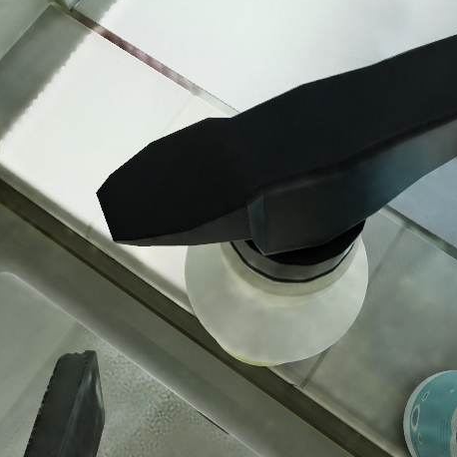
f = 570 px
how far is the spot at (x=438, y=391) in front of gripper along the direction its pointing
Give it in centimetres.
9.4
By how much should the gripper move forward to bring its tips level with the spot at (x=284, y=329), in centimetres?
4.6
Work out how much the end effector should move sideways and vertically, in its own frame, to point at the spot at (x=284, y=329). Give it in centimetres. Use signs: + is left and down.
[-0.2, 3.5]
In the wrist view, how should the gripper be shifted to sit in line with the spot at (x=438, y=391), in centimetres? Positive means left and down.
[-8.2, 11.5]
